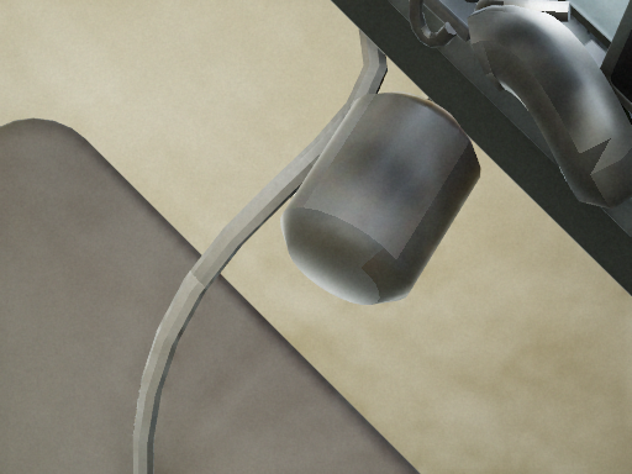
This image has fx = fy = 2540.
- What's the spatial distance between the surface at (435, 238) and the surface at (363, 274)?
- 20 mm
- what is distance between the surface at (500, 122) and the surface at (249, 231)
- 67 mm
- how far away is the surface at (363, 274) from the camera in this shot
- 564 mm
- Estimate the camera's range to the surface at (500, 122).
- 565 mm
